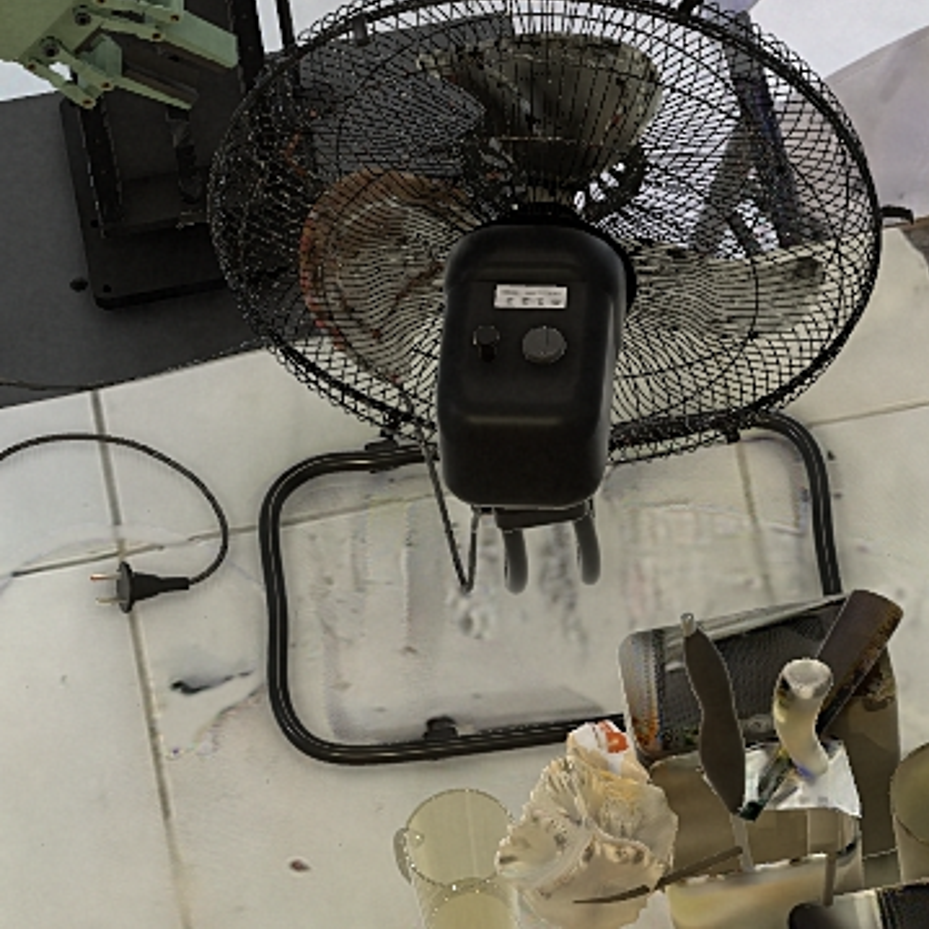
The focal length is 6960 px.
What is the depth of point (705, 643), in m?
4.073
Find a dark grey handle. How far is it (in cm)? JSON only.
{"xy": [699, 650], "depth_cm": 407.1}
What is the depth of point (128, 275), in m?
5.187
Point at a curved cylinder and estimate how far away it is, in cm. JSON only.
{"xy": [793, 694], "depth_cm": 411.7}
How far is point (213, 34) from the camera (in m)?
4.136
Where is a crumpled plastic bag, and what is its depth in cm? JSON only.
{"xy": [578, 834], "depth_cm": 411.0}
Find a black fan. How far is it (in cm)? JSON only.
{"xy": [511, 438], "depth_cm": 413.6}
